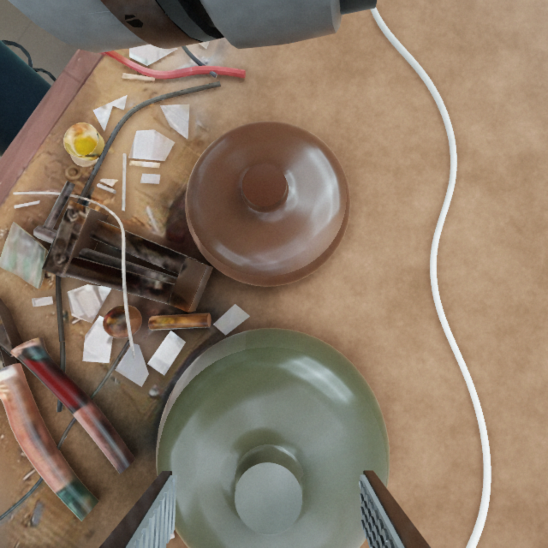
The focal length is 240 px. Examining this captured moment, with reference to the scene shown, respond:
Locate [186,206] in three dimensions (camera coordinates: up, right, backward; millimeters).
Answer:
(54, -71, -197)

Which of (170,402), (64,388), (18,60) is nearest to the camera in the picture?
(170,402)

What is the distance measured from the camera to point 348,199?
0.192 metres

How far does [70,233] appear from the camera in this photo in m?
0.198

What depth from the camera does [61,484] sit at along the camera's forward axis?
0.639 ft

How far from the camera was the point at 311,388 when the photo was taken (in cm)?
16.3

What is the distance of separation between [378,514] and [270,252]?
0.144 meters

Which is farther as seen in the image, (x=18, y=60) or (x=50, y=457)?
(x=18, y=60)

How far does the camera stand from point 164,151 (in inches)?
8.80

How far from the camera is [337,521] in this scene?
0.156 m

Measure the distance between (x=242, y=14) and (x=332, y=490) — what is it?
22.7 cm

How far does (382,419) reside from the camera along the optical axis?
178 millimetres

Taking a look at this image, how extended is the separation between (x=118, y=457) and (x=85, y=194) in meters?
0.226

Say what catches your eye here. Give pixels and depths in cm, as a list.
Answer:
- orange-brown cylinder [173, 320]: 20.3 cm
- white cord [472, 543]: 19.2 cm
- bench vise [81, 241]: 20.2 cm
- brown round cover [256, 217]: 17.9 cm

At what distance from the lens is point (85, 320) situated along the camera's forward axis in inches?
8.48

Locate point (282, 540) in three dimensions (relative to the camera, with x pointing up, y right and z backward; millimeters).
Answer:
(-170, 5, -156)

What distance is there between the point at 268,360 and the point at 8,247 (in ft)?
0.824

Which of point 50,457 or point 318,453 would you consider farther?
point 50,457
